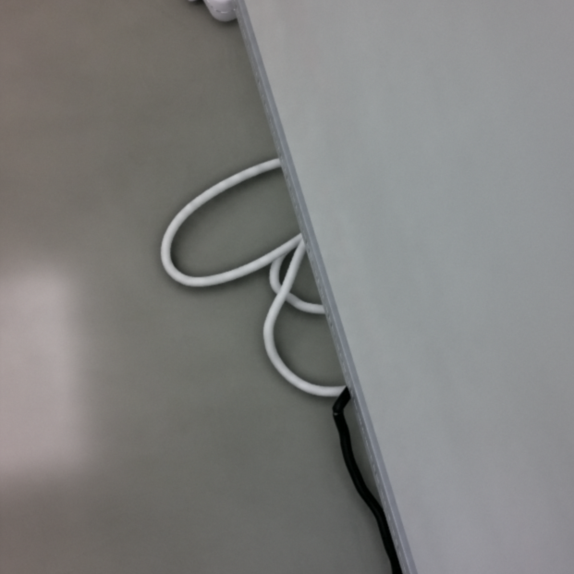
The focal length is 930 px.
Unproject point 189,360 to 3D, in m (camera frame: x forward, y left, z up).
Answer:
(0.704, 0.074, -0.055)

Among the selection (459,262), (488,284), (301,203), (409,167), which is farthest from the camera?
(301,203)

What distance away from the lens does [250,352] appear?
2.322ft

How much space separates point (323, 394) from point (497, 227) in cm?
40.5

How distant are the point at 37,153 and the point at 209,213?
146 mm

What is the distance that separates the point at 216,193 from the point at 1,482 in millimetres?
268

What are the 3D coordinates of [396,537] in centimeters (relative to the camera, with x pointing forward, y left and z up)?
(60.8, -7.2, -16.4)

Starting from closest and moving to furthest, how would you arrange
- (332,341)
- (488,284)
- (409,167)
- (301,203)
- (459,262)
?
(488,284) → (459,262) → (409,167) → (301,203) → (332,341)

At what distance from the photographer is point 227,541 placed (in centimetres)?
66.8

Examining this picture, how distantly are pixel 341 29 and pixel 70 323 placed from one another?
0.364 metres

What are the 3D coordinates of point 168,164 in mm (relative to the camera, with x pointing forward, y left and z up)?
(748, 95, 98)

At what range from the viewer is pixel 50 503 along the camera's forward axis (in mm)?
670

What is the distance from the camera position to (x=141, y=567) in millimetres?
661

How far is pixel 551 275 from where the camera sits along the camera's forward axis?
26.8cm

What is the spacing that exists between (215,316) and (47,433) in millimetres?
152

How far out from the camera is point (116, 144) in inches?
29.54

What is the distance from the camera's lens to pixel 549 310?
275 mm

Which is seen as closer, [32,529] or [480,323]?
[480,323]

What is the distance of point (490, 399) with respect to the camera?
0.353m

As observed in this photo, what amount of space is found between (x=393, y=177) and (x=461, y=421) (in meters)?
0.111

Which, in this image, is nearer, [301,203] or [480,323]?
[480,323]

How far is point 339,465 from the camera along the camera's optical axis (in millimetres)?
687

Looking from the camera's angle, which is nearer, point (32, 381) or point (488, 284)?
point (488, 284)
